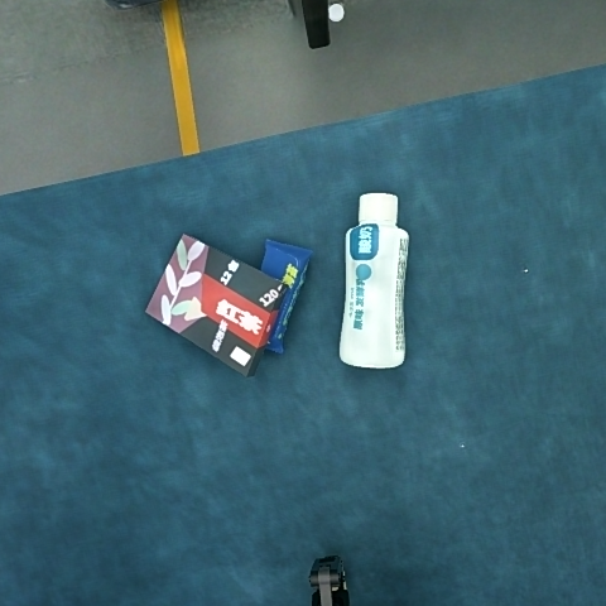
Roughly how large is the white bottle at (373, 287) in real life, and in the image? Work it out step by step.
Physical span ≈ 14.2 cm
Endpoints: (371, 367), (376, 219)
Apparent span = √((376 − 371)² + (367 − 219)²) = 148 px
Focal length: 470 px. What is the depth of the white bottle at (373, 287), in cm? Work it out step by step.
Distance from the camera = focal length × physical span ÷ apparent span = 470 × 14.2 ÷ 148 = 45.1 cm
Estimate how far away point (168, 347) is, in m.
0.524
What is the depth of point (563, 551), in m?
0.506
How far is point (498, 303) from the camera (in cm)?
50.2
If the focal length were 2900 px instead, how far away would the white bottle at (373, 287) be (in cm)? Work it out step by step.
Distance from the camera = focal length × physical span ÷ apparent span = 2900 × 14.2 ÷ 148 = 278.2 cm
